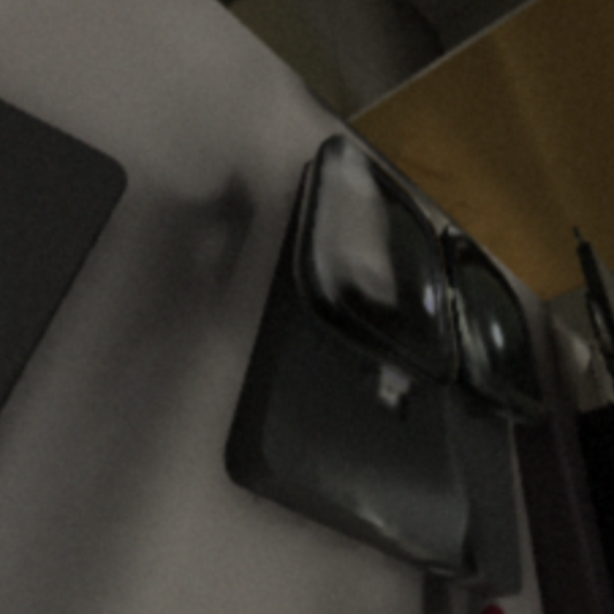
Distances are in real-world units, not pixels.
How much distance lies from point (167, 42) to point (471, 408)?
164mm

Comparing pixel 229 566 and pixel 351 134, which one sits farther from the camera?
pixel 351 134

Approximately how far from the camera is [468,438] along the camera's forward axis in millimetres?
164

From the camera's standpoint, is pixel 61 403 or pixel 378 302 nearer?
pixel 61 403

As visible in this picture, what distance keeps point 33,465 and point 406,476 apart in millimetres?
83

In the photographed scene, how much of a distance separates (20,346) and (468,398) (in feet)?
0.44

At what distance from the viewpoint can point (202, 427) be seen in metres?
0.12

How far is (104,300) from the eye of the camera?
0.366 ft

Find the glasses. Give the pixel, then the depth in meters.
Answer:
(430, 300), 0.149 meters

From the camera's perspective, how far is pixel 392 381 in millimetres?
145

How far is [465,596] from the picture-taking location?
16.0cm

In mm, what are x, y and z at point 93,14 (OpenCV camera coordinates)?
(-57, -81, 124)

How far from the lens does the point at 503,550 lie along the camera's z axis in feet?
0.52

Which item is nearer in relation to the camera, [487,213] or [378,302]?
[378,302]

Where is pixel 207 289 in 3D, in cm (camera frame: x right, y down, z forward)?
(-2.2, -0.8, 12.7)

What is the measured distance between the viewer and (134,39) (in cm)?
13.0

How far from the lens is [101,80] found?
121mm

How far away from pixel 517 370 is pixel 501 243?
92.7 centimetres
